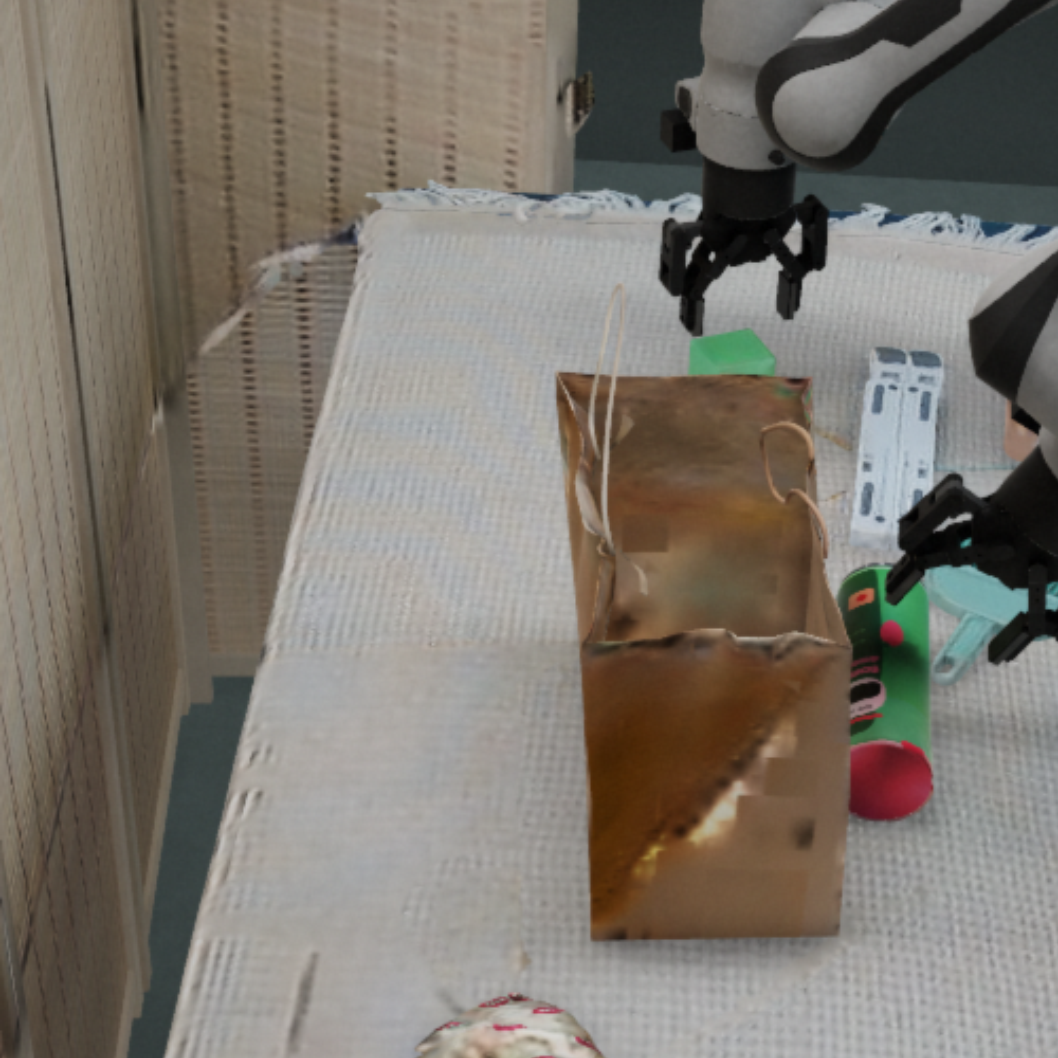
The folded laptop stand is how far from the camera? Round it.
About 2.1m.
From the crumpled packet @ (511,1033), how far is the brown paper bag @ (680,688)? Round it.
About 0.2m.
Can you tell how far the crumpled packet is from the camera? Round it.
About 1.5m.
